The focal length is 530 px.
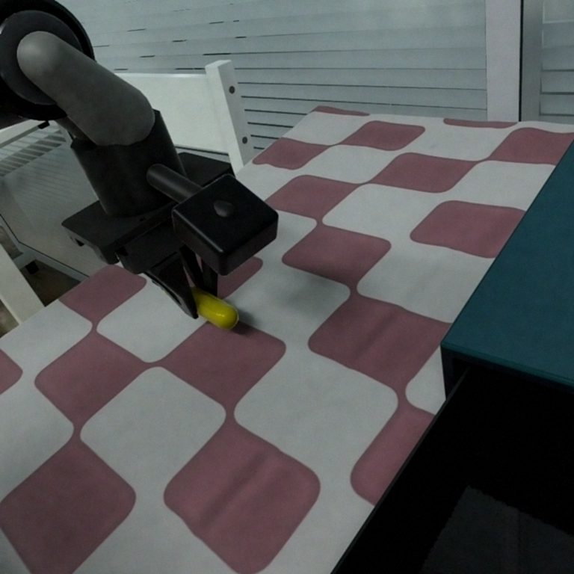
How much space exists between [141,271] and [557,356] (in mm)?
228

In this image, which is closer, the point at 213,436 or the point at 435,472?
the point at 435,472

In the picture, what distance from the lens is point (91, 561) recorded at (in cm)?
28.3

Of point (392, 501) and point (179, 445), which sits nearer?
point (392, 501)

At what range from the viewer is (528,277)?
0.885 feet

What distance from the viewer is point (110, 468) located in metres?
0.330

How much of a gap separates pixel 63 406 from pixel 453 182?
1.255ft

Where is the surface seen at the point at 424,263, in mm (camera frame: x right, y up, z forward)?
(106, 18, 408)

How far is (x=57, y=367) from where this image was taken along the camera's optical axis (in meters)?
0.424

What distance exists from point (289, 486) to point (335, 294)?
0.530 ft

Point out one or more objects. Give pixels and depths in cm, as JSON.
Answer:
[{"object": "yellow handled screwdriver", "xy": [217, 312], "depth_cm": 36.8}]

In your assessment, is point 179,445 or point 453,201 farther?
point 453,201

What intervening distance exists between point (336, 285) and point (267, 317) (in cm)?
6.0

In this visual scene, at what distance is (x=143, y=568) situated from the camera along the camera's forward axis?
0.273 metres

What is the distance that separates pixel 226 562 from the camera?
0.867 ft

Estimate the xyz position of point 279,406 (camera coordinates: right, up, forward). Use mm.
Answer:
(-5, -76, 334)

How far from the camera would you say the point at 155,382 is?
38.0 centimetres

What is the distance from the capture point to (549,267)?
0.890 feet
